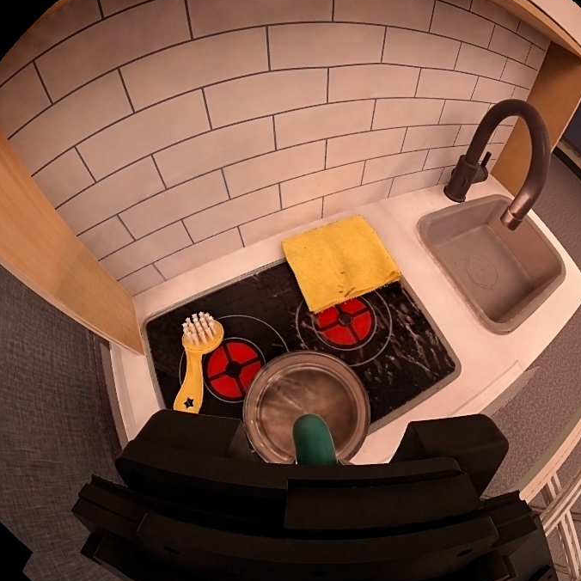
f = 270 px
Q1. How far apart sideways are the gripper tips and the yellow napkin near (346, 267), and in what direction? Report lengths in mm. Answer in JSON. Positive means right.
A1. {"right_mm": 31}

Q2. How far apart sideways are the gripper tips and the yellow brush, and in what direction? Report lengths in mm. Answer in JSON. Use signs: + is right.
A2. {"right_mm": -102}

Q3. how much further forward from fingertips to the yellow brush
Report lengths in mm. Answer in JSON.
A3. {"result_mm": 91}

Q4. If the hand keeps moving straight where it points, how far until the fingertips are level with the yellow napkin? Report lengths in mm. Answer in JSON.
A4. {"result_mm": 167}

